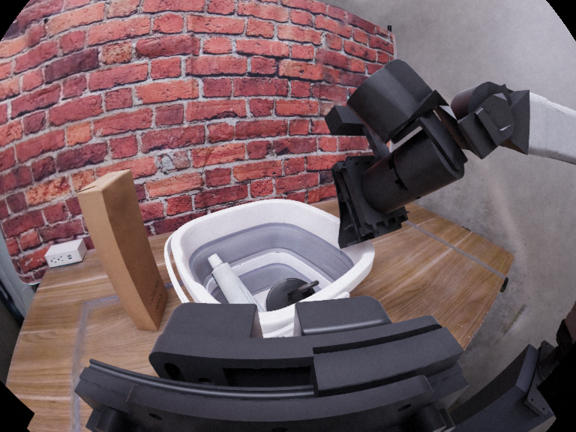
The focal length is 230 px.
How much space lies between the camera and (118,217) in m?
0.28

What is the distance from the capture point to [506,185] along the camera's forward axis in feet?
1.91

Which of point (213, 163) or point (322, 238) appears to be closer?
point (322, 238)

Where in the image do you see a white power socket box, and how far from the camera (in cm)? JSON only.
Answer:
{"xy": [62, 258], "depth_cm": 45.3}

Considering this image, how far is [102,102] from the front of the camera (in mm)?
439

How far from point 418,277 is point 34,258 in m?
1.18

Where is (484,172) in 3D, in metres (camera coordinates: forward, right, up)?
(0.660, 0.756, 0.166)

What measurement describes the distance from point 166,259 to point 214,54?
597 mm

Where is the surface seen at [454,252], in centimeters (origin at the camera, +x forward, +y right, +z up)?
(61.3, 53.9, -11.8)

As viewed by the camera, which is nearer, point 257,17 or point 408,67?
point 408,67

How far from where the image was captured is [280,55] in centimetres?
62.9

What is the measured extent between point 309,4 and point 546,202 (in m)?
1.09

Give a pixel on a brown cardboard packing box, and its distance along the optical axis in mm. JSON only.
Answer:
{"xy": [112, 216], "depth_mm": 262}

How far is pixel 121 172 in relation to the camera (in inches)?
11.78

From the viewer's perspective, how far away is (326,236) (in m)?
0.36

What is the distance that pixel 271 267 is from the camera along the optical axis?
437mm

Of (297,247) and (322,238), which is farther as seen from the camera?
(297,247)

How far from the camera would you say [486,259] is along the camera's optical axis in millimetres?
563

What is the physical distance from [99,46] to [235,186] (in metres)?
0.63
